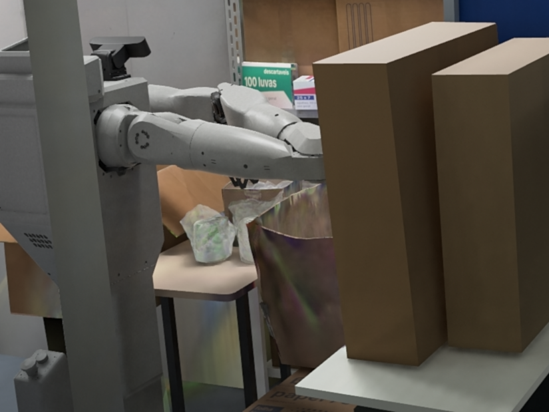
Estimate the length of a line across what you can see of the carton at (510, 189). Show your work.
Actual span ≈ 64.5 cm
Edge pixels: (505, 42), (517, 352)
Apparent span = √((517 − 505)² + (352 − 42)²) = 310 px
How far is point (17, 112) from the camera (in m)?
2.817
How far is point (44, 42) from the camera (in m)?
2.443
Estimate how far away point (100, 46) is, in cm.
314.4
